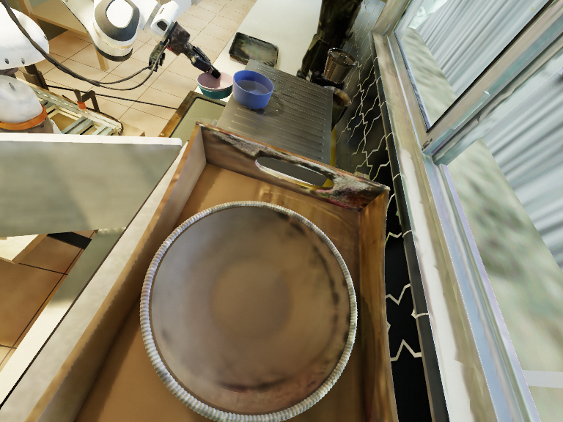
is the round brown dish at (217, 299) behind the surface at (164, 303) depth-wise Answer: Yes
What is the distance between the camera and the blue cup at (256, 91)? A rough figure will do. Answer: In camera coordinates, the blue cup at (256, 91) has a depth of 68 cm.
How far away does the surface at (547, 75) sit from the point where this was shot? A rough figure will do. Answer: The surface at (547, 75) has a depth from the camera of 45 cm.
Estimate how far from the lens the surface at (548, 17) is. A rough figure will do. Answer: The camera's distance to the surface at (548, 17) comes out to 41 cm.
